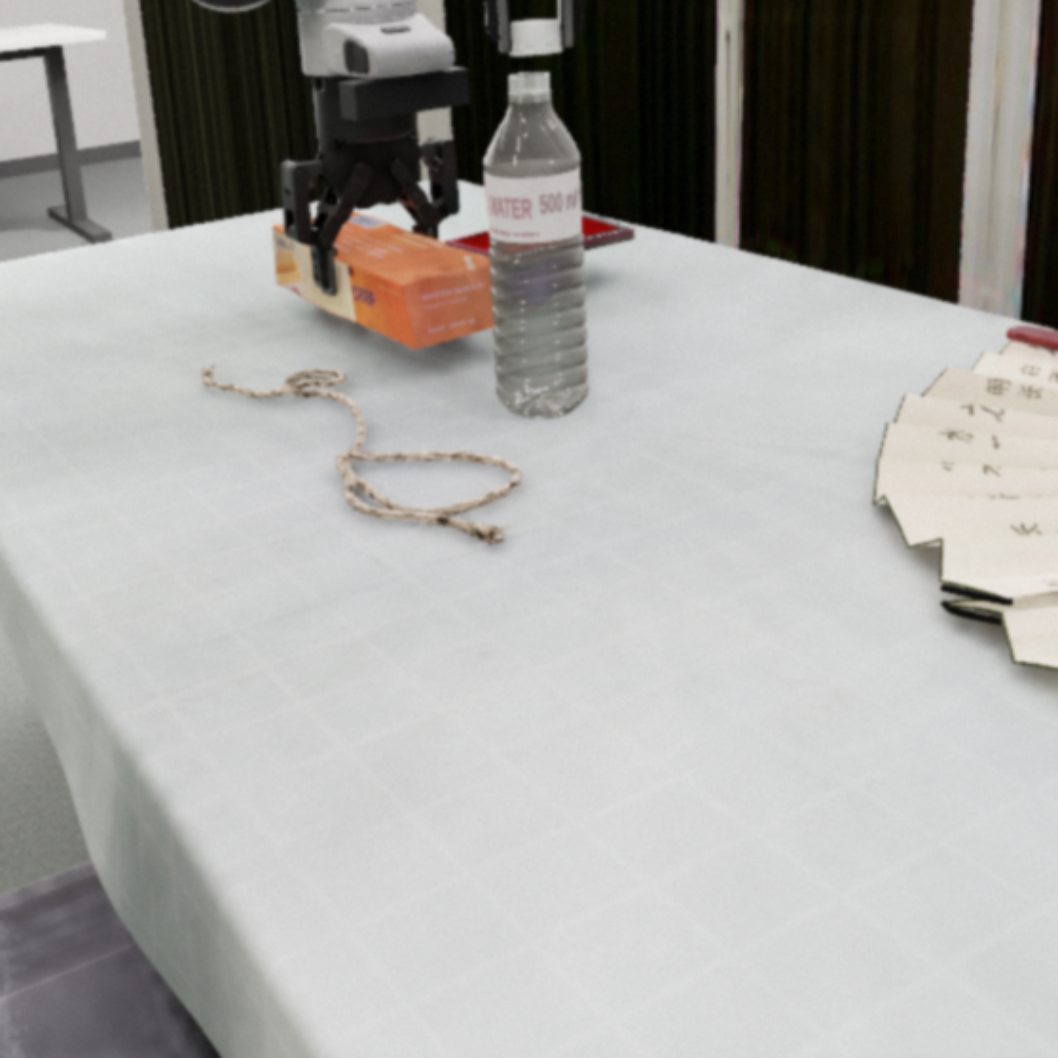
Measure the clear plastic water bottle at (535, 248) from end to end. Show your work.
Physical size ≈ 21.2 cm
Endpoints: (527, 72), (543, 416)
Apparent size = √((543 - 527)² + (416 - 72)²) = 344 px
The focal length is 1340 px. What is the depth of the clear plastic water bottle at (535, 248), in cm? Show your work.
Distance = focal length × physical size / apparent size = 1340 × 21.2 / 344 = 82.6 cm
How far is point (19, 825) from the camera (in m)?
1.694
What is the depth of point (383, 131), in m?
0.977
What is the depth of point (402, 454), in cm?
80.4
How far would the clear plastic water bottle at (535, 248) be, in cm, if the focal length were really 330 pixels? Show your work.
Distance = focal length × physical size / apparent size = 330 × 21.2 / 344 = 20.3 cm
